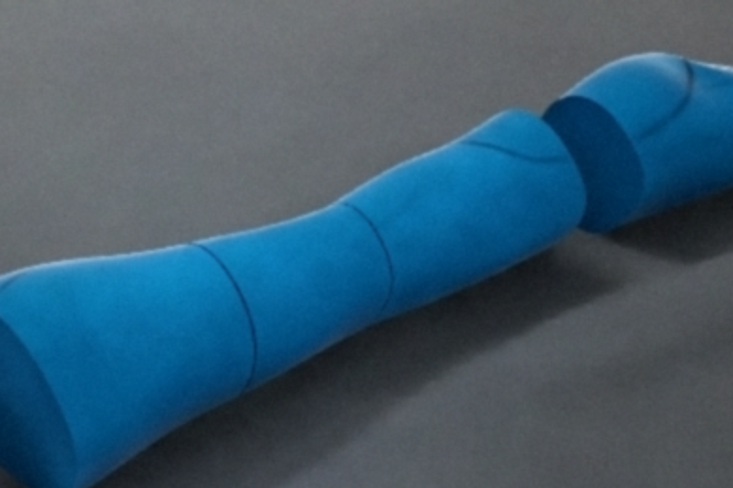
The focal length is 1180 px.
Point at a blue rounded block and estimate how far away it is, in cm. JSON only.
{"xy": [656, 130], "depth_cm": 20.6}
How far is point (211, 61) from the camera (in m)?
0.295
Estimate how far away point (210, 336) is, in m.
0.161
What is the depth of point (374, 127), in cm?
26.0
